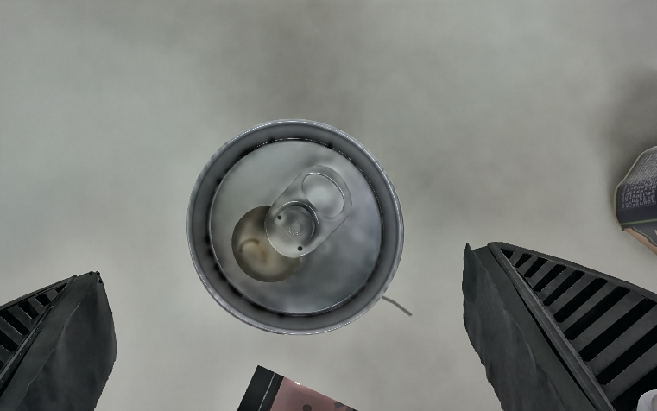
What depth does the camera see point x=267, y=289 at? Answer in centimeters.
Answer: Close to 14.0 cm.
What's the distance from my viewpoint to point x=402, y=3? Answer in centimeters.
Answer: Around 30.3 cm.
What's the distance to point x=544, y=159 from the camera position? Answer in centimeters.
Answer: 30.0 cm from the camera.
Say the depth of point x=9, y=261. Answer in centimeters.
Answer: Looks like 28.8 cm.
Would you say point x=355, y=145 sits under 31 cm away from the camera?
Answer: Yes
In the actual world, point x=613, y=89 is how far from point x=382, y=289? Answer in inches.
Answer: The distance is about 9.2 in.
